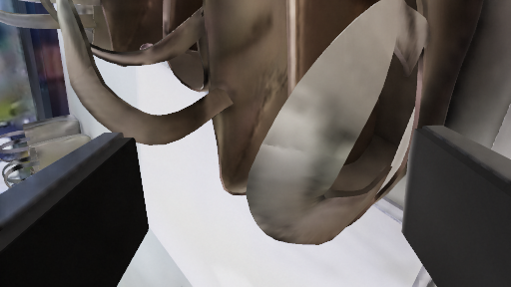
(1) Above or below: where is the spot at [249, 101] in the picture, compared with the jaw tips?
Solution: The spot at [249, 101] appears above the jaw tips in the picture.
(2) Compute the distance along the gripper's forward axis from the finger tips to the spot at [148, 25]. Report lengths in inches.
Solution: Still 15.9 inches.
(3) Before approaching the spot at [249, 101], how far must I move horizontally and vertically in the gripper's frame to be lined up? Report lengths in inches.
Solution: You'd move 0.6 inches left and 1.5 inches down.
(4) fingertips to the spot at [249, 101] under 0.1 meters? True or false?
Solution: false
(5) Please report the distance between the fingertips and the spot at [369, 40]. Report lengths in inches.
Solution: That's about 2.1 inches.
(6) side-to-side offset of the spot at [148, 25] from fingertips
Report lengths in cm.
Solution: 15.5 centimeters left.
